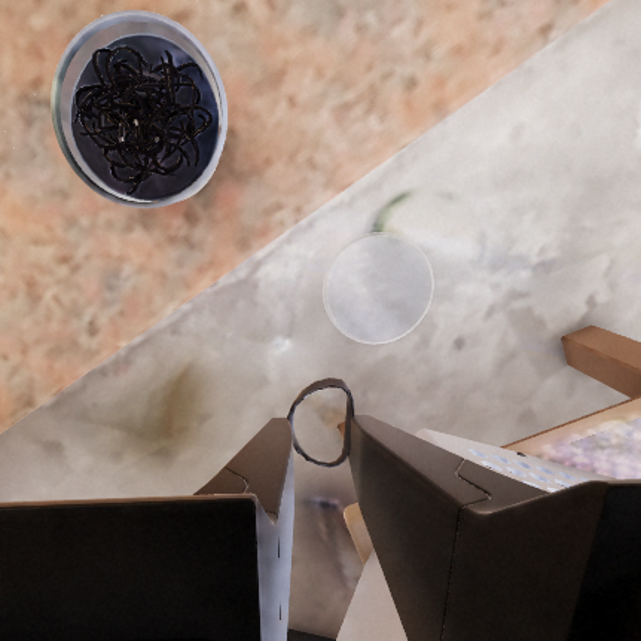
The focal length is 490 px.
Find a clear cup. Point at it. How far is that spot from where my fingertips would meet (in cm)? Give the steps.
Where the fingertips would meet: pixel (316, 438), depth ≈ 11.6 cm
Clear cup: pixel (134, 26), depth ≈ 21.6 cm
Ahead = object depth - fingertip depth = 21.6 - 11.6 = 10.0 cm
Right of the fingertips ≈ -6.7 cm
Down from the fingertips ≈ -17.3 cm
Total distance = sqrt(ahead^2 + right^2 + down^2) = sqrt(10.0^2 + (-6.7)^2 + (-17.3)^2) = 21.1 cm
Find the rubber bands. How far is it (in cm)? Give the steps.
Pixel: (156, 133)
Edge pixels: (77, 150), (209, 84)
Apparent size = sqrt((209 - 77)^2 + (150 - 84)^2) = 148 px
Actual size ≈ 6.9 cm
Distance from the camera = focal length * actual size / apparent size = 490 * 6.9 / 148 = 22.8 cm
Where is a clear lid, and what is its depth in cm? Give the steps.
Pixel: (385, 304)
Edge pixels: (378, 232), (378, 343)
Apparent size = 343 - 232 = 111 px
Actual size ≈ 8.1 cm
Distance from the camera = focal length * actual size / apparent size = 490 * 8.1 / 111 = 35.8 cm
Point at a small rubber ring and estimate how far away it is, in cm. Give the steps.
Pixel: (329, 381)
Edge pixels: (287, 419), (350, 424)
Apparent size = sqrt((350 - 287)^2 + (424 - 419)^2) = 63 px
Actual size ≈ 1.5 cm
Distance from the camera = focal length * actual size / apparent size = 490 * 1.5 / 63 = 11.7 cm
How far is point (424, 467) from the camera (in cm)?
7.7
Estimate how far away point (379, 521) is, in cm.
9.3
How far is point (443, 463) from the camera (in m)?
0.079
